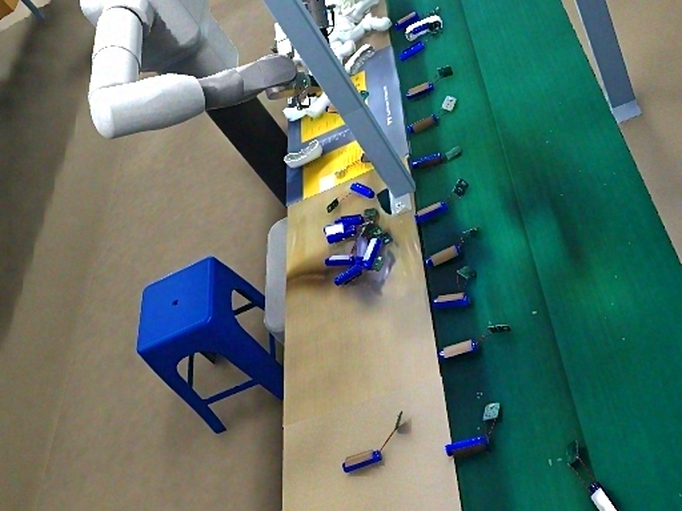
### What's nearer the camera in this picture, the blue battery at (x=432, y=210) or the spot at pixel (x=255, y=248)?
It's the blue battery at (x=432, y=210).

### Estimate the true distance between the spot at pixel (x=280, y=285) and the spot at pixel (x=189, y=198).
It's about 1.24 m.

### When you look at this picture and think about how far things are from the camera, which would you say is nearer, the grey metal post at (x=340, y=95) or the stool at (x=187, y=293)?
The grey metal post, I think.

### What is the depth value of the spot at pixel (x=509, y=37)?
Roughly 1.81 m.

### Guess how far the piled battery at (x=372, y=256) is from the lens.
Roughly 1.55 m from the viewpoint.

### Which one is more distant from the lens: the spot at pixel (x=280, y=285) or the spot at pixel (x=520, y=375)?
The spot at pixel (x=280, y=285) is further.

### The spot at pixel (x=189, y=198) or the spot at pixel (x=188, y=328), which one's closer?
It's the spot at pixel (x=188, y=328).

